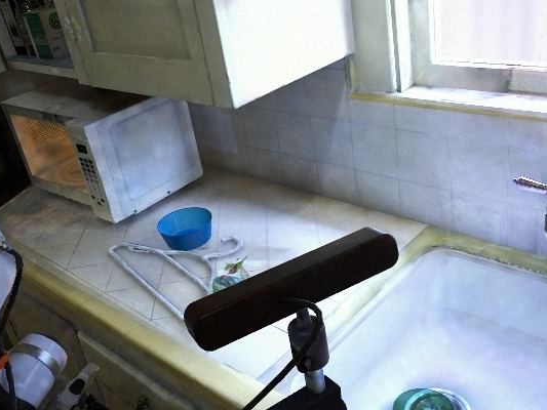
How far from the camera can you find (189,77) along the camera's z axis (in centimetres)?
99.5

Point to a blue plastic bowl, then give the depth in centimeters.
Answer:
(188, 231), 132.4 centimeters

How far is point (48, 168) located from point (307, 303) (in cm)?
141.8

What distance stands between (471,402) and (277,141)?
27.32 inches

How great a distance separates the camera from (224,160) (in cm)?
157.2

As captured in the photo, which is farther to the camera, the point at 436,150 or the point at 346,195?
the point at 346,195

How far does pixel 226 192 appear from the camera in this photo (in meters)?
1.471

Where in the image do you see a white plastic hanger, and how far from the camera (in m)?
(201, 257), 1.205 m

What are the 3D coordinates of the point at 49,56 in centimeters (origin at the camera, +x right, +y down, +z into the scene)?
(-54.4, -36.0, 144.8)

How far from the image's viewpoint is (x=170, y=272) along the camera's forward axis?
1.191 m

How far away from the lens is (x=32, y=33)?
1442 millimetres

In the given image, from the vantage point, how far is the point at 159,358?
0.965 m

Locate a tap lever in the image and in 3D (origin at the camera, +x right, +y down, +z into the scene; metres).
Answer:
(521, 183), at (0.381, -0.032, 0.919)

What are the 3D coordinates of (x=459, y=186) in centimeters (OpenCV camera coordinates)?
(34.3, -3.5, 110.6)

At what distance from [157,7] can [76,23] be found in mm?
266

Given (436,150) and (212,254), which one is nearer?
(436,150)

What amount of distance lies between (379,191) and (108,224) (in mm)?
639

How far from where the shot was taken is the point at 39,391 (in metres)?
1.026

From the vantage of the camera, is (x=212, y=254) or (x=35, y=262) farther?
(x=35, y=262)

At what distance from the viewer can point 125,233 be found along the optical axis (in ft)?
4.476
